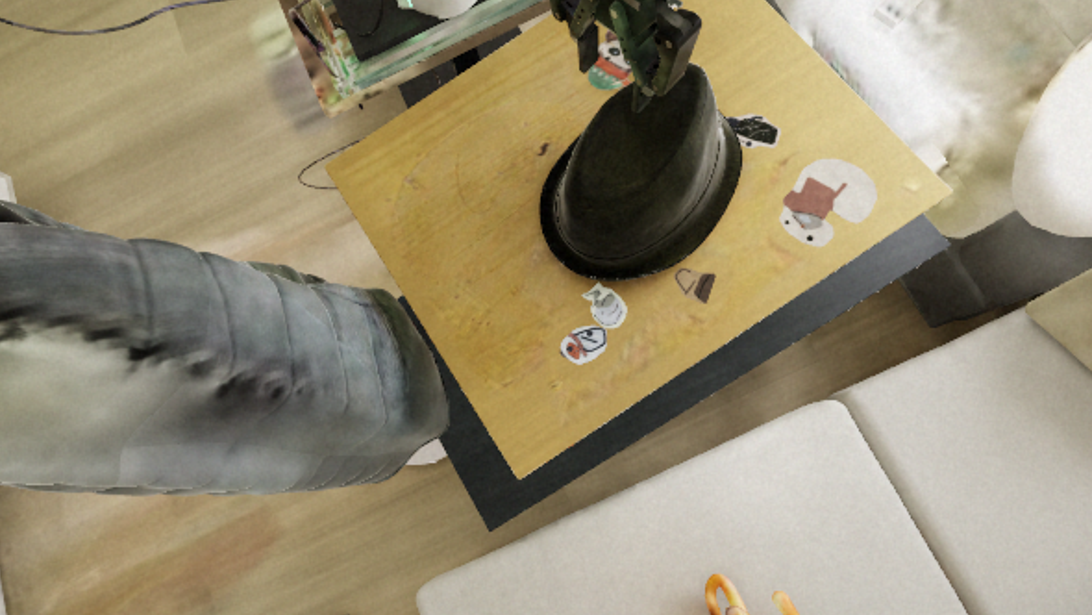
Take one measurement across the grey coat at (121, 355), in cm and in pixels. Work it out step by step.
True span ≈ 20.8 cm
Opposite edges: (84, 492), (153, 239)
Span in the image = √((153 - 84)² + (492 - 239)²) = 262 px
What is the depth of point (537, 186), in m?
0.608
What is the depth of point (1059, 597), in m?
0.905
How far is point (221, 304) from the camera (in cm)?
40.4
